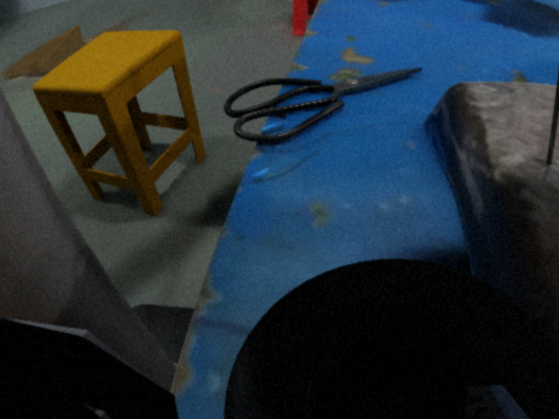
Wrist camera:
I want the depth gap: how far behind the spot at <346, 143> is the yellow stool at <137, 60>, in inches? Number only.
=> 29.6
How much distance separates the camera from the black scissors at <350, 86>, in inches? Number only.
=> 15.7
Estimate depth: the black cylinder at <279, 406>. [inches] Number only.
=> 5.2
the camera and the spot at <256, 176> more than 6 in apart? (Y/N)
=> Y.
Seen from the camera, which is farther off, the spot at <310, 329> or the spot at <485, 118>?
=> spot at <485, 118>
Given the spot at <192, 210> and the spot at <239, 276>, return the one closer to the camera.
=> spot at <239, 276>
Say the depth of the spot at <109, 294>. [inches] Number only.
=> 23.3
